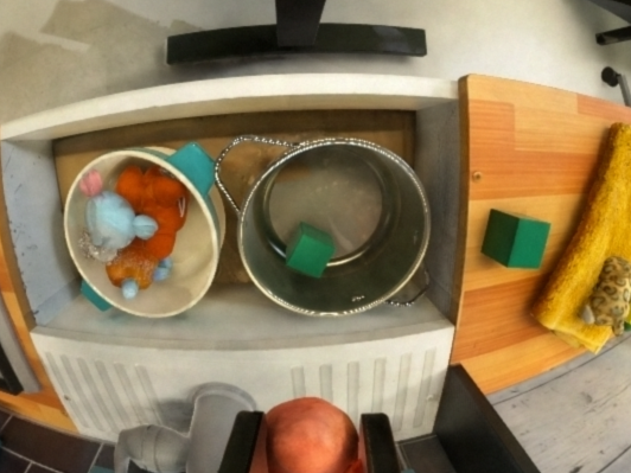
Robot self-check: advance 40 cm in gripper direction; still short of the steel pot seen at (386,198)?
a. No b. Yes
a
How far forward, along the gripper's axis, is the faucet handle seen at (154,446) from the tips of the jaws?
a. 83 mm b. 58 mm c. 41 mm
c
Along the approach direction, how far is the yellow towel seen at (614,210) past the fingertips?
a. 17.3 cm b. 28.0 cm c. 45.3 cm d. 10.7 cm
d
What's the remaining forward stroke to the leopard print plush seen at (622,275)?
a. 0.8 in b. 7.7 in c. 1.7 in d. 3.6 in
d
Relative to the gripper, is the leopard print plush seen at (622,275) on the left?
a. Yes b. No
b
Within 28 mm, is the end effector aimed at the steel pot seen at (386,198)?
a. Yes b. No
b
